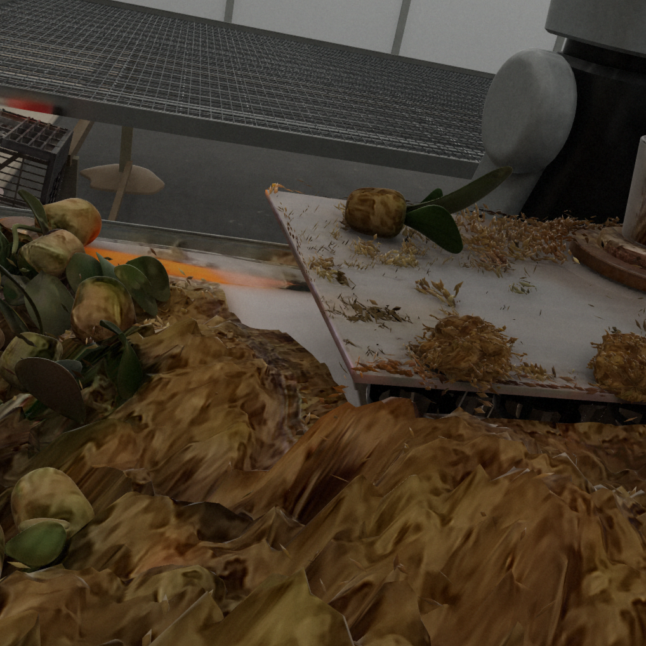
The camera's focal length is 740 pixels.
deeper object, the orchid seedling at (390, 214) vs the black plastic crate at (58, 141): black plastic crate
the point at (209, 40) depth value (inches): 90.7
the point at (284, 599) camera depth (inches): 8.2
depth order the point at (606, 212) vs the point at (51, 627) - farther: point at (606, 212)
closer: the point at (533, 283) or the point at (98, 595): point at (98, 595)
